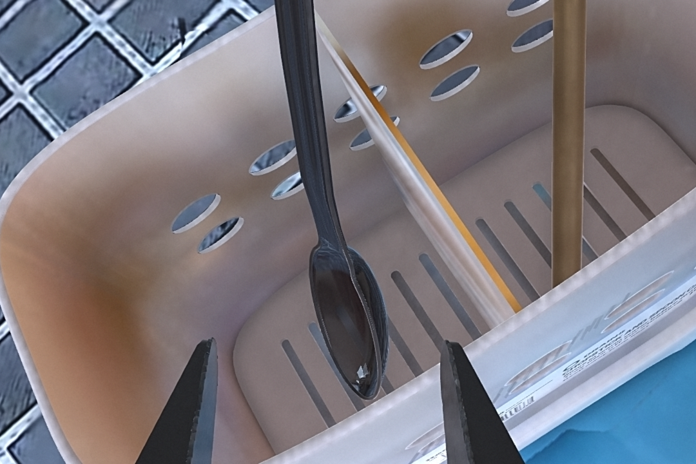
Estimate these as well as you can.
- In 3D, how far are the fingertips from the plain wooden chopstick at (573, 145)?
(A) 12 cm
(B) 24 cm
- A
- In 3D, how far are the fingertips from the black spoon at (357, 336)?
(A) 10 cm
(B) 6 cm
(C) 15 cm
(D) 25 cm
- C
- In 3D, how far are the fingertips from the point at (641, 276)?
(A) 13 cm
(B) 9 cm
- B
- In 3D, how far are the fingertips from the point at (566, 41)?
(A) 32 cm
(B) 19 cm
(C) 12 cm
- C
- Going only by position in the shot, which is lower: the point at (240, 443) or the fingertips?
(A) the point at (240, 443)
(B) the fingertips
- A
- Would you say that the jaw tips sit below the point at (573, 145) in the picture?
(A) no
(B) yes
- B
